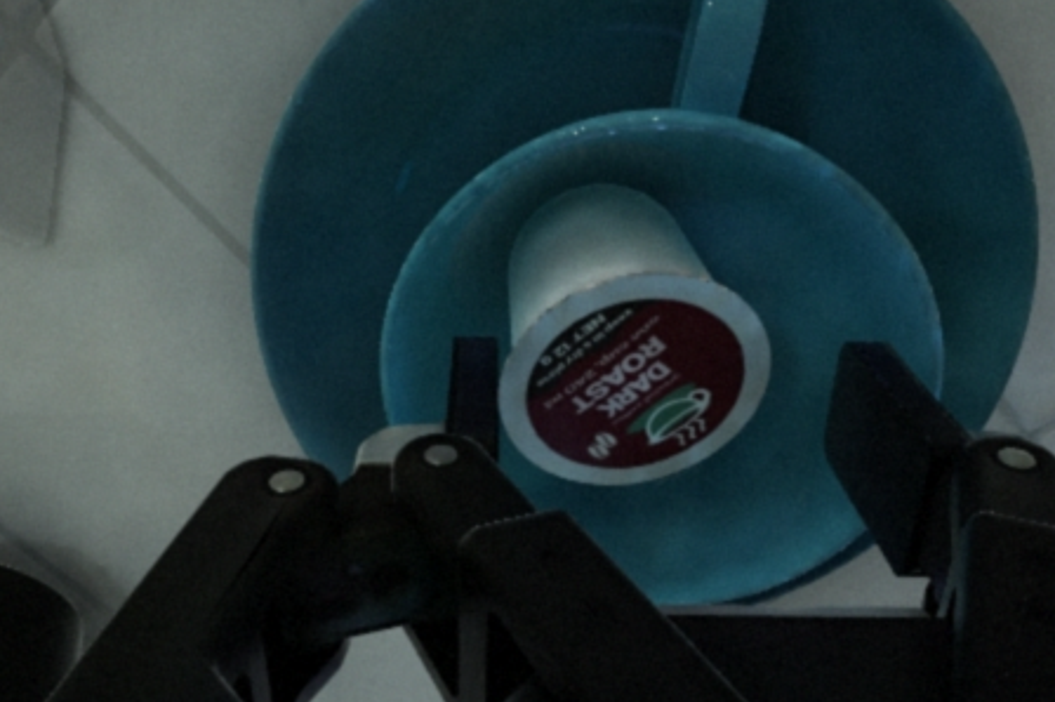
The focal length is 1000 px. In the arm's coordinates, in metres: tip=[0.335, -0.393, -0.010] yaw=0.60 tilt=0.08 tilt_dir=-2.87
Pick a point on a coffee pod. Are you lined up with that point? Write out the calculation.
Coffee pod: at (611, 269)
Spot straight below the gripper: (653, 362)
Error right in the image ≈ -0.009 m
Error up in the image ≈ 0.016 m
Image right, in the arm's axes = (cos(yaw), sin(yaw)) = (cos(0.60), sin(0.60)) = (0.825, 0.565)
Image up, in the arm's axes = (-sin(yaw), cos(yaw)) = (-0.565, 0.825)
Move = error right × image right + error up × image up = -0.009 × (0.825, 0.565) + 0.016 × (-0.565, 0.825) = (-0.016, 0.008) m
Target = tip + move = (0.335, -0.393) + (-0.016, 0.008) = (0.319, -0.385) m
Distance to move = √((-0.016)² + 0.008²) = 0.018 m
Lined up (within 0.02 m)? 0.018 < 0.02, so yes
